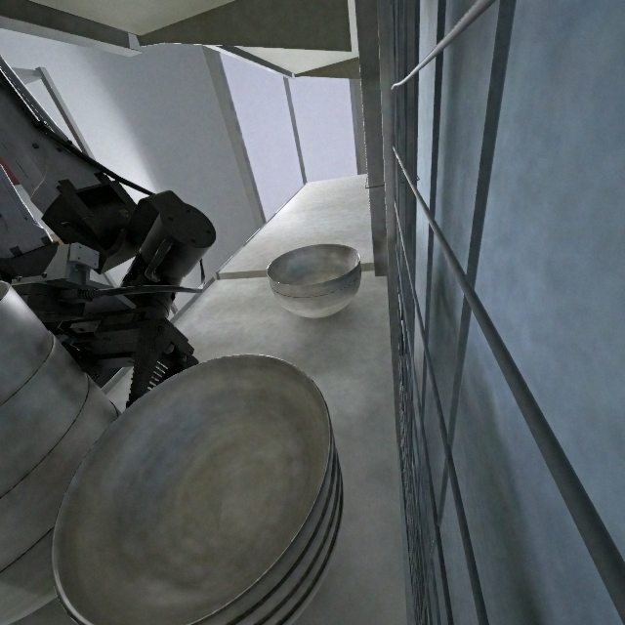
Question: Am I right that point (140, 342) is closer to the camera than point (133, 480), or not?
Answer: nope

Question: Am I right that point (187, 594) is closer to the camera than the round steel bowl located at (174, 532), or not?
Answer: yep

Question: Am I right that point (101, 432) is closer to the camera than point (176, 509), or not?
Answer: nope

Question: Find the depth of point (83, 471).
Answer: about 13.5 cm

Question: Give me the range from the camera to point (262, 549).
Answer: about 12.8 cm

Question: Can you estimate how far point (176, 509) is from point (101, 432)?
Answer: about 7.6 cm

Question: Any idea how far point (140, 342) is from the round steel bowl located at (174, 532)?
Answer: about 15.0 cm

